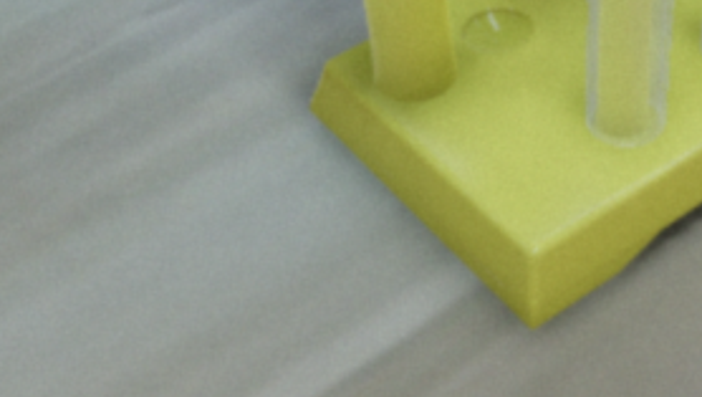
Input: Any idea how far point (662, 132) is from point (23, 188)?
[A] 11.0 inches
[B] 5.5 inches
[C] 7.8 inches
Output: B
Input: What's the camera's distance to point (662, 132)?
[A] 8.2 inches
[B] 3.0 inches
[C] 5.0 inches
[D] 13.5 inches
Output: A
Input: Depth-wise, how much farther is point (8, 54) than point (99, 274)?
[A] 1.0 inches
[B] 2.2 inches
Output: B
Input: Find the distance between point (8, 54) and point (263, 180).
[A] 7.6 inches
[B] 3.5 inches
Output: B
